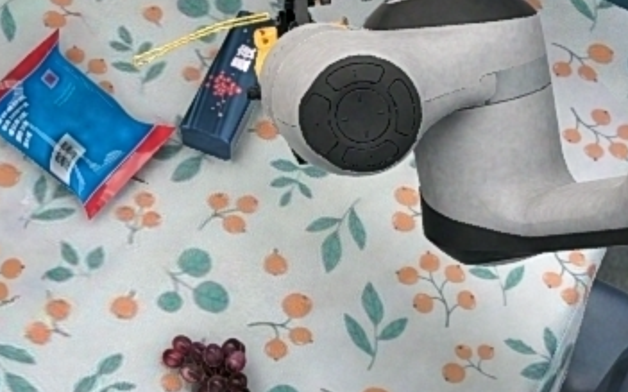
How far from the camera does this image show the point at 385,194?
1.287 metres

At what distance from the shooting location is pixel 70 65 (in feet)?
4.284

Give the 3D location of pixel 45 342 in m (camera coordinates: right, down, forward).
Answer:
(-0.253, 0.139, 1.189)

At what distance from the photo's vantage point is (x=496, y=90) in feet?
2.518

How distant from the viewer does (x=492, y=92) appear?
2.506 ft

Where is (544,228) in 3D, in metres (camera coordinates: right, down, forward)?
(0.139, 0.019, 0.750)

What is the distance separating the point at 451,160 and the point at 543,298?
491mm

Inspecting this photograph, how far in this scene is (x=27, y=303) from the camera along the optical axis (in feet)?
3.963

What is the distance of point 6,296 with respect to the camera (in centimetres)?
121.0

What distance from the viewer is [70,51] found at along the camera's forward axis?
1.349 m

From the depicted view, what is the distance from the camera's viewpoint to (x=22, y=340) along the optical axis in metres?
1.189

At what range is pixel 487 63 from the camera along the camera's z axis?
2.492 feet

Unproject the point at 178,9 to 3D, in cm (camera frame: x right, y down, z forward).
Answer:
(-14.8, -20.2, 138.4)

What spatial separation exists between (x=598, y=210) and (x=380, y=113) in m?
0.137
